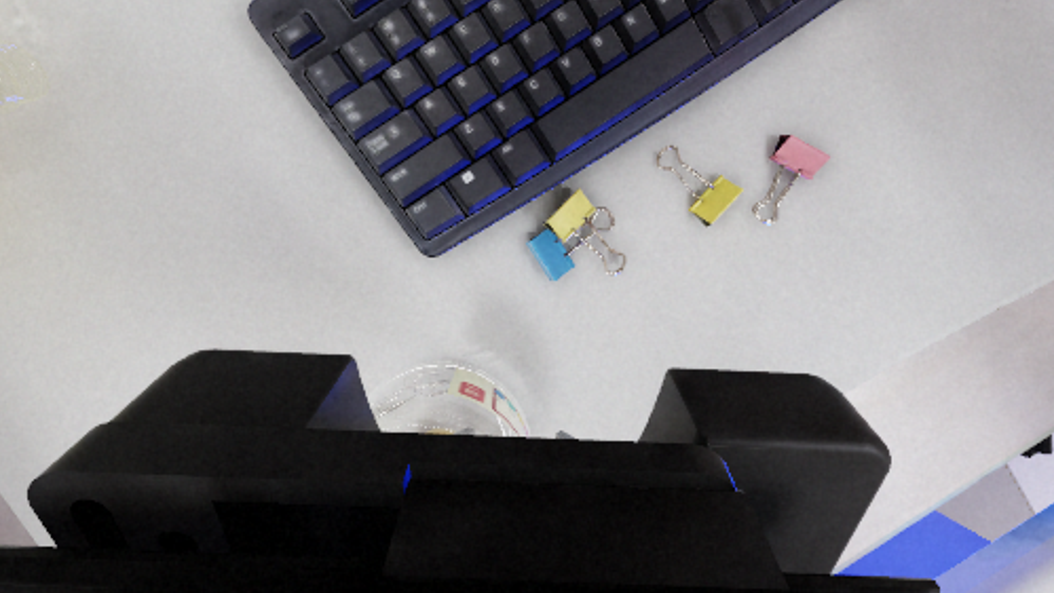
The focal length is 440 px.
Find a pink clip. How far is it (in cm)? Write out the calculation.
Location: (791, 148)
Endpoints: (763, 223), (807, 143)
Size in pixels = sqrt((807 - 763)**2 + (223 - 143)**2) = 91 px
Real size ~ 4.8 cm
Distance from the camera = focal length * real size / size in pixels = 440 * 4.8 / 91 = 23.2 cm
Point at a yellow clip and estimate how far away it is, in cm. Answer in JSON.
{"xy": [565, 218], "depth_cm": 23.0}
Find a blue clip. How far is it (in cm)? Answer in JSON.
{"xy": [552, 266], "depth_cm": 23.3}
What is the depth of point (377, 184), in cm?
21.5
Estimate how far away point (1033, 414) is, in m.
0.32
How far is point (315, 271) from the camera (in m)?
0.24
